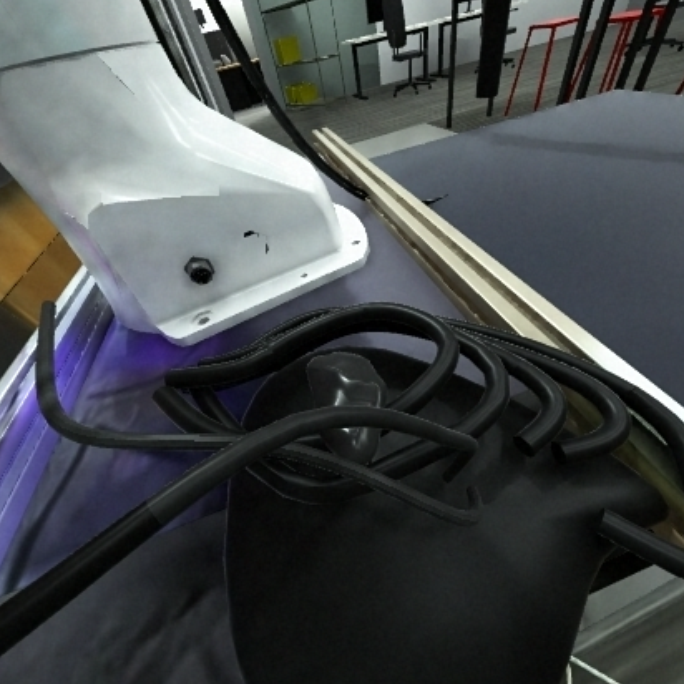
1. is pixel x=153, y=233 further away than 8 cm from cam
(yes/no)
yes
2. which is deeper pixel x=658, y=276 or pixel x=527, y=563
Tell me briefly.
Between pixel x=658, y=276 and pixel x=527, y=563, the greater distance from the camera belongs to pixel x=658, y=276.
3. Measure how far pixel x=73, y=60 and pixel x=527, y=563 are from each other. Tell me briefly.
A string stretched from pixel x=73, y=60 to pixel x=527, y=563 would measure 26.4 cm.
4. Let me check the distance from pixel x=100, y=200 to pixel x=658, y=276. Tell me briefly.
The straight-line distance between pixel x=100, y=200 and pixel x=658, y=276 is 36.4 cm.
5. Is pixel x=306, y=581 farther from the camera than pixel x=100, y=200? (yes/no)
no
